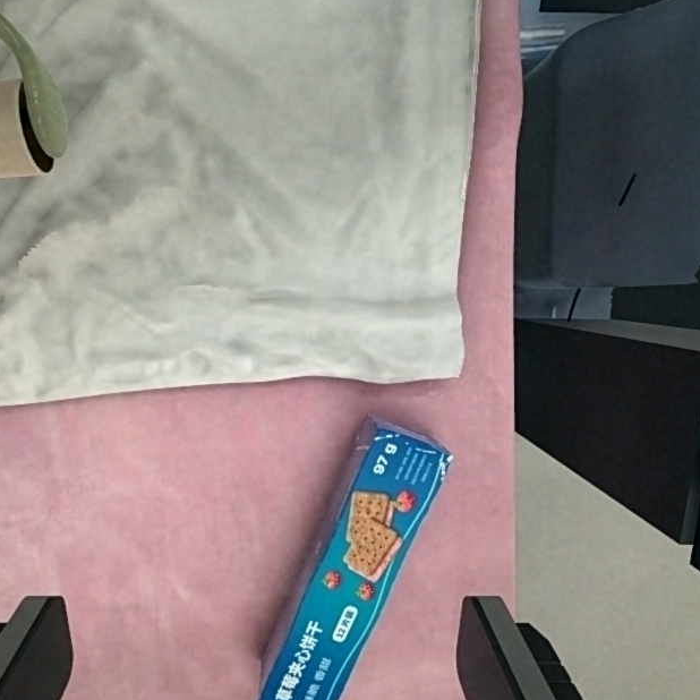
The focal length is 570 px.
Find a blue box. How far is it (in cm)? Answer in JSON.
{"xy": [342, 558], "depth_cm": 37.0}
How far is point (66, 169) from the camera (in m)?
0.35
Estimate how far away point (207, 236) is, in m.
0.37
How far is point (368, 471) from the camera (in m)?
0.36
